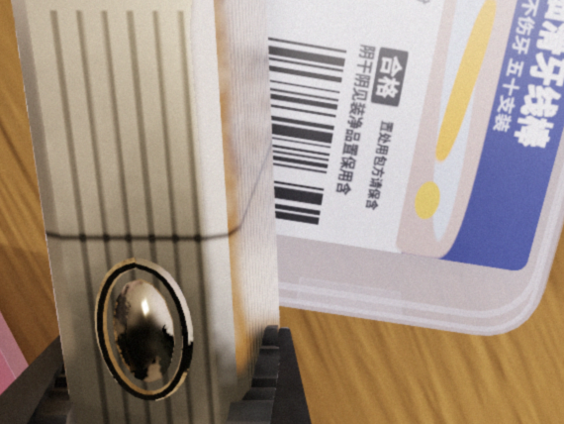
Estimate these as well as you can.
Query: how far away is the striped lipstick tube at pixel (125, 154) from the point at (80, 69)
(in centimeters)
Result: 0.7 cm.
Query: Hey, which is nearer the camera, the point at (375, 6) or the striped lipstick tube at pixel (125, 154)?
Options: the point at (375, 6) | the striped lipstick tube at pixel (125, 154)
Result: the striped lipstick tube at pixel (125, 154)
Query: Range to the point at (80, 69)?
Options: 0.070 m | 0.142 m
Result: 0.070 m
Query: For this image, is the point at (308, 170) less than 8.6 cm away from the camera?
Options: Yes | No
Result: No
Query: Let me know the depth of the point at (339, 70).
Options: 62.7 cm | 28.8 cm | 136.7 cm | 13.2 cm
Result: 13.2 cm
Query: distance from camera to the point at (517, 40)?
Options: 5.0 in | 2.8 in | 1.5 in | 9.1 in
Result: 5.0 in
